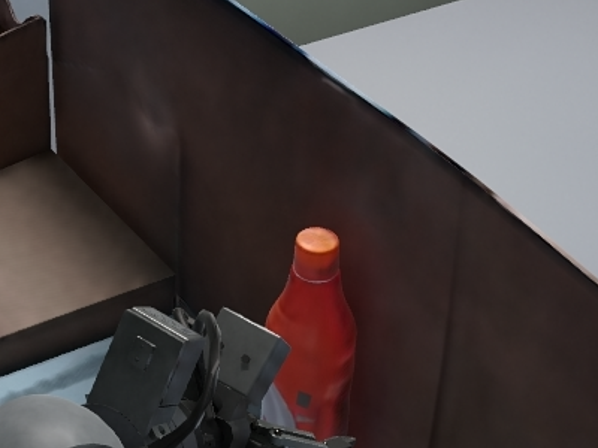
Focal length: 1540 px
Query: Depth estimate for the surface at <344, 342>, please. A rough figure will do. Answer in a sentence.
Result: Along the camera's viewing axis, the surface at <344, 342> is 1.4 m out.
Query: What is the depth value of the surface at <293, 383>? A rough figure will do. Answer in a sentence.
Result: Looking through the camera, the surface at <293, 383> is about 1.4 m away.
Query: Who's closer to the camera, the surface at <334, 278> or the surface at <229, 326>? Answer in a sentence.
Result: Between the surface at <229, 326> and the surface at <334, 278>, the nearer to the camera turns out to be the surface at <229, 326>.
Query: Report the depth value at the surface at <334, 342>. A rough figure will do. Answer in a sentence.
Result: The z-distance from the camera to the surface at <334, 342> is 1.4 m.
